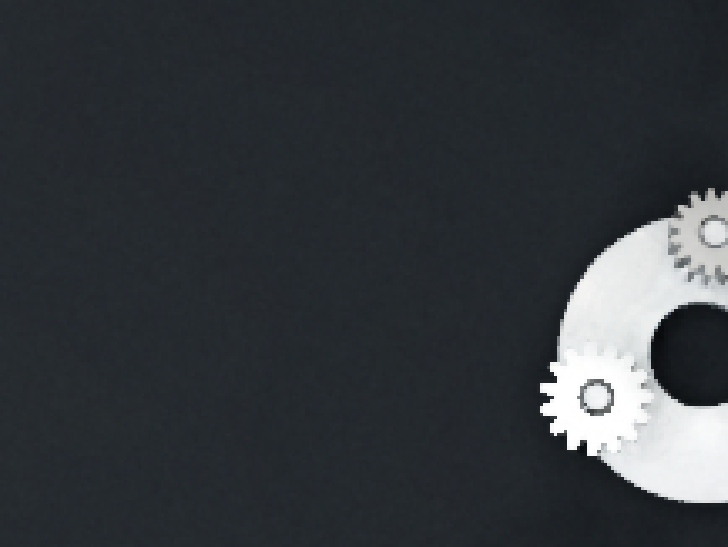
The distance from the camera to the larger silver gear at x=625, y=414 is 38.6 centimeters.
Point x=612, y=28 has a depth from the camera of 46.1 centimeters.
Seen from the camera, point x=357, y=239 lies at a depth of 47.9 centimeters.
